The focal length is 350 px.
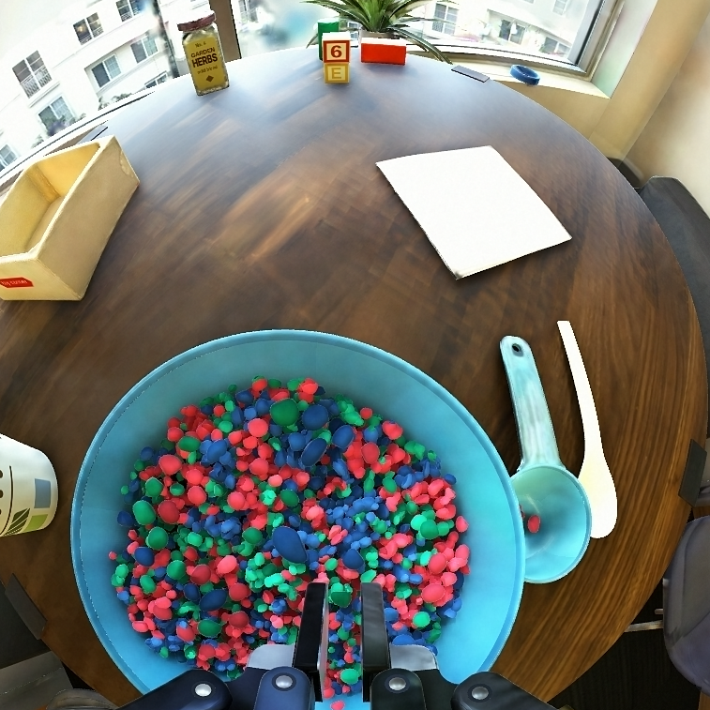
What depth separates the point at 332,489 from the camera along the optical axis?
0.137 metres

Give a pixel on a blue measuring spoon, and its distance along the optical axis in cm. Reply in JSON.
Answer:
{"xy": [560, 538], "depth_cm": 15.3}

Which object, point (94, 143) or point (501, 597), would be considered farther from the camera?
point (94, 143)

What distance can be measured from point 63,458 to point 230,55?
0.905 m

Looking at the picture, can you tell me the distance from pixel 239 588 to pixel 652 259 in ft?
1.337

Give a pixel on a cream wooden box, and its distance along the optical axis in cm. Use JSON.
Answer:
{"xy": [36, 256], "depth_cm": 15.9}

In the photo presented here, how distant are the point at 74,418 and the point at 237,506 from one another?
15.8 centimetres

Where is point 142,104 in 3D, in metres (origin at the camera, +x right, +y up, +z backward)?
(-0.289, 0.341, -0.328)

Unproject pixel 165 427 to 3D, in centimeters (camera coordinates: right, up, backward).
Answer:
(-8.2, -3.1, -13.4)

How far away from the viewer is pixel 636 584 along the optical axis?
5.84 inches

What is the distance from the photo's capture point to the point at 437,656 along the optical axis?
102 mm

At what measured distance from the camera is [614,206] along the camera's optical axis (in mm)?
268

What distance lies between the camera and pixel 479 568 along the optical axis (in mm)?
115

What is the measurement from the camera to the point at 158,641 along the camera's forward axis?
95mm

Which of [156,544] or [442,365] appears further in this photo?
[442,365]

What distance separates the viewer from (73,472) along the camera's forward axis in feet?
0.560

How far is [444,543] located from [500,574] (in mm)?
28

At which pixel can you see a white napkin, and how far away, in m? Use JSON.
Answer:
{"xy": [446, 188], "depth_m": 0.252}

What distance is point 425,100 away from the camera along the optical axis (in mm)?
314

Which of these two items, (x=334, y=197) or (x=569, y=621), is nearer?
(x=569, y=621)
